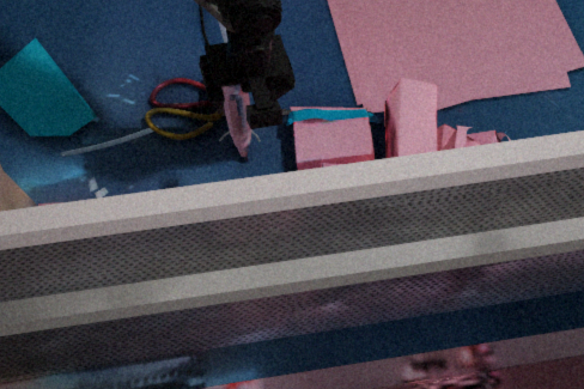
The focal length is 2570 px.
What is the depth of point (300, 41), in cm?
358.4
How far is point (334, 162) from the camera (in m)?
3.467
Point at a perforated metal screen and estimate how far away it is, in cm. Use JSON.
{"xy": [71, 305], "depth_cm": 305.0}
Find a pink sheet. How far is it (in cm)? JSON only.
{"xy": [373, 95], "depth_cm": 354.8}
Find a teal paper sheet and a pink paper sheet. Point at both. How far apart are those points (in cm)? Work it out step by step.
Teal paper sheet: pixel (36, 89), depth ≈ 349.6 cm
Pink paper sheet: pixel (474, 29), depth ≈ 361.8 cm
Gap across the image ≈ 60.8 cm
Depth gap = 361.8 - 349.6 = 12.2 cm
Straight-line distance = √(gap across the image² + depth gap²) = √(60.8² + 12.2²) = 62.0 cm
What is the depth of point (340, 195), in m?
2.895
